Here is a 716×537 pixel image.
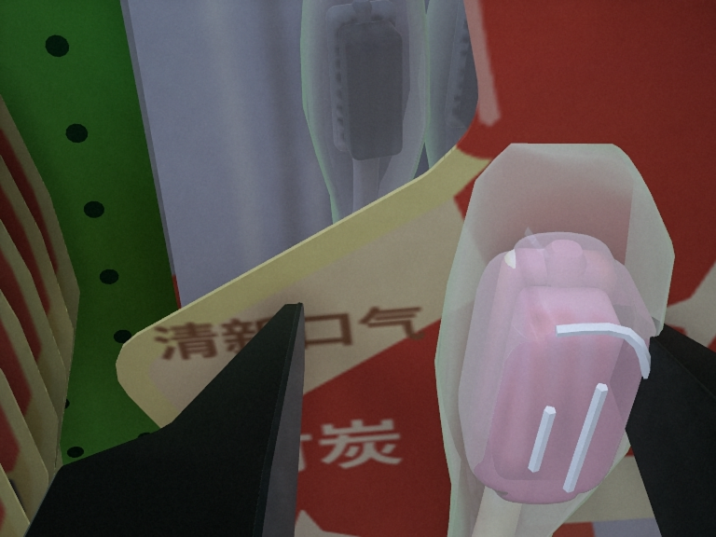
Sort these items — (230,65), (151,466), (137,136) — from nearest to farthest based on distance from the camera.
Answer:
1. (151,466)
2. (230,65)
3. (137,136)

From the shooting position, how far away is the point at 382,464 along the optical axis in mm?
100

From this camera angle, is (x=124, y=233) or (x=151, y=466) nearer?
(x=151, y=466)

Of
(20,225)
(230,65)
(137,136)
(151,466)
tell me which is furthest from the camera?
(137,136)

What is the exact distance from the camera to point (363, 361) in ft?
0.293

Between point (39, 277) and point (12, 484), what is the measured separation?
5.3 cm

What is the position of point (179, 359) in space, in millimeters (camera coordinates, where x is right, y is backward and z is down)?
(-20, -89, 10)

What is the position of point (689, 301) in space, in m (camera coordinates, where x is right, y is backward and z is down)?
(0.036, -0.085, 0.004)

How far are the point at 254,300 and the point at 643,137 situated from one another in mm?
42

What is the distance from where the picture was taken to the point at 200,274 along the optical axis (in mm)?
152

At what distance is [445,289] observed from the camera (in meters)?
0.083

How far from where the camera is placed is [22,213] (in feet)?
0.650

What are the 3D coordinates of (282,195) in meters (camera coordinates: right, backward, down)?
(-0.014, -0.146, -0.013)

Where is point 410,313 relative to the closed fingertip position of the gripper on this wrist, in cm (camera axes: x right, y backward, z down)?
(-0.4, -0.4, -0.1)

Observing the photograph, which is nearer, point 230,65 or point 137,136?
point 230,65

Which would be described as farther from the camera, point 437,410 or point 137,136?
point 137,136

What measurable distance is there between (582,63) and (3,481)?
0.482ft

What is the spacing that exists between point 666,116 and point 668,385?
2.5 cm

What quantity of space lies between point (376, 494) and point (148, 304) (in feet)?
0.571

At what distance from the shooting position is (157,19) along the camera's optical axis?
12.1cm

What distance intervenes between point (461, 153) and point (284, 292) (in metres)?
0.024

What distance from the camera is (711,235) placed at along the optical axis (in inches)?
3.15

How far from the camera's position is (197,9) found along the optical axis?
0.400 ft

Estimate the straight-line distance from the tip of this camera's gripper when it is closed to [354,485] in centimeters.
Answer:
3.3

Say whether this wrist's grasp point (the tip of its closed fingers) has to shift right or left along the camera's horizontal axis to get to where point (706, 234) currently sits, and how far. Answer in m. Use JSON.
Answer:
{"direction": "right", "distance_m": 0.025}

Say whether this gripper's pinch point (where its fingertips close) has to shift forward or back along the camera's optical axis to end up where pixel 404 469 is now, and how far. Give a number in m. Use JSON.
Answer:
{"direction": "forward", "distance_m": 0.019}

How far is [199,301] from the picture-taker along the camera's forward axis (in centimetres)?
8.4
